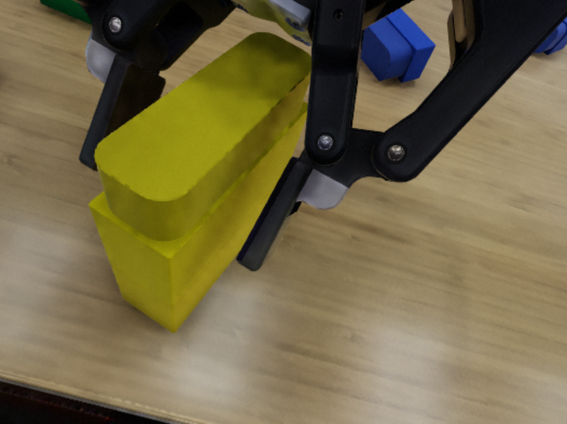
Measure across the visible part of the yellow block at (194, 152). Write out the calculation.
True size ≈ 10.4 cm
Endpoints: (107, 257), (288, 41)
Size in pixels = √((288 − 107)² + (257 − 41)²) = 282 px
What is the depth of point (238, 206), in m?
0.14
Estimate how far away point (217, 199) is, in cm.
11.8
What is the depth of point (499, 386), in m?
0.19
